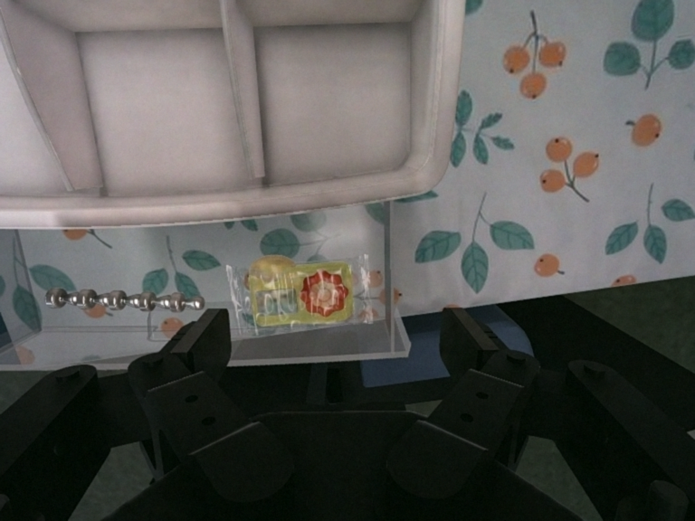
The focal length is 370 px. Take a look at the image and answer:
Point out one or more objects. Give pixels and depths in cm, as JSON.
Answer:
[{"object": "yellow packet", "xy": [258, 292], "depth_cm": 18.6}]

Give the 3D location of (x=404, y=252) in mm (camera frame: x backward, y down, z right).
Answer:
(-340, -7, 52)

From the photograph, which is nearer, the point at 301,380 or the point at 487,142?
the point at 487,142

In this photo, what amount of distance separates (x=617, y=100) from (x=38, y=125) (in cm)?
38.5

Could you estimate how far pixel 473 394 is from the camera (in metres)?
0.079

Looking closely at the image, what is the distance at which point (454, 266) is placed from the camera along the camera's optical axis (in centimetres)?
34.4

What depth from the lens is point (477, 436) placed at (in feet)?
0.221

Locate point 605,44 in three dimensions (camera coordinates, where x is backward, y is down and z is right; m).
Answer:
(-0.300, -0.173, 0.207)

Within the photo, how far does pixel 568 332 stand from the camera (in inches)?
24.09

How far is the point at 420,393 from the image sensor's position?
108.8cm

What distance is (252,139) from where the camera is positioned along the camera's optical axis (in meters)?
0.119

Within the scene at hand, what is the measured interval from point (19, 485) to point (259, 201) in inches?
3.26

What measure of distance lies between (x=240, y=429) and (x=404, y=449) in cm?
3.0

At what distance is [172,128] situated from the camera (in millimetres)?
132

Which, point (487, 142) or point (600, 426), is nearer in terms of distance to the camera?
point (600, 426)

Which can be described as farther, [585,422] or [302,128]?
[302,128]

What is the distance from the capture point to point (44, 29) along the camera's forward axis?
0.112 metres
